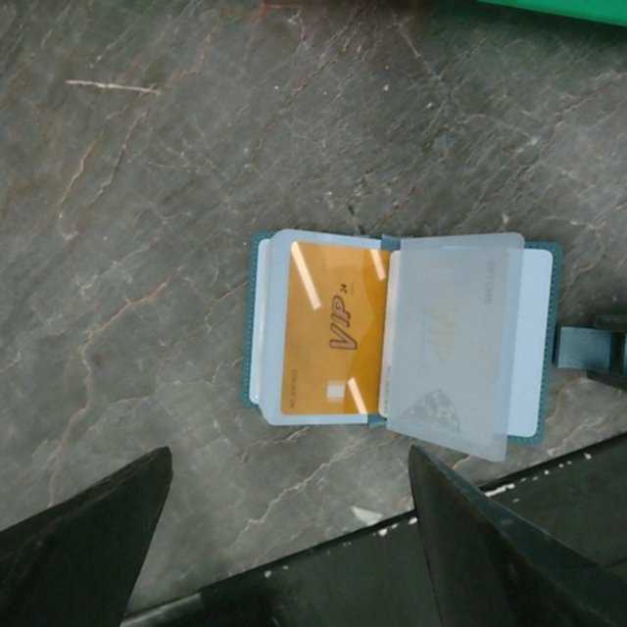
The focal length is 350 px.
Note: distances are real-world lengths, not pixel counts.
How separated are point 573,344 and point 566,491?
0.08m

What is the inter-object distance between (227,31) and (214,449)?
9.97 inches

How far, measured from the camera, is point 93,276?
22.7cm

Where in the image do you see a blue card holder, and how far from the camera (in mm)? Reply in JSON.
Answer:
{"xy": [455, 348], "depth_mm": 156}

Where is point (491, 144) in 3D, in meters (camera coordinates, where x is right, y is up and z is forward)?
(0.094, 0.089, 0.183)

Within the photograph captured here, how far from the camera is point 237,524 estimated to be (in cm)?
21.3

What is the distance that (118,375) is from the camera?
225mm

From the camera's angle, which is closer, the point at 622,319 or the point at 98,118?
the point at 622,319

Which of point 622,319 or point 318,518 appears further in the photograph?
point 318,518

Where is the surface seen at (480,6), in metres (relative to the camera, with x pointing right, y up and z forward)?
(0.088, 0.162, 0.182)

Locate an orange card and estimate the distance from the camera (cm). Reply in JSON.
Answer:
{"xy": [319, 300], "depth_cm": 17.2}

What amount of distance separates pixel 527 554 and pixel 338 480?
0.502 ft

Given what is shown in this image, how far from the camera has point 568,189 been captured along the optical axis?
0.18m

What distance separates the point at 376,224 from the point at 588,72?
0.417 ft

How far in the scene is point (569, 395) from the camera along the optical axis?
17.9cm

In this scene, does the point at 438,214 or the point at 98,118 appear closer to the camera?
the point at 438,214

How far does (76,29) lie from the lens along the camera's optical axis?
0.738 ft

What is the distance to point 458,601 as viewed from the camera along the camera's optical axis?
0.08m

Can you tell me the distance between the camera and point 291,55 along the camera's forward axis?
0.20 m

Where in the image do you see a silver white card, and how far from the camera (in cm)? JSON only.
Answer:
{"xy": [385, 387], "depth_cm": 17.8}
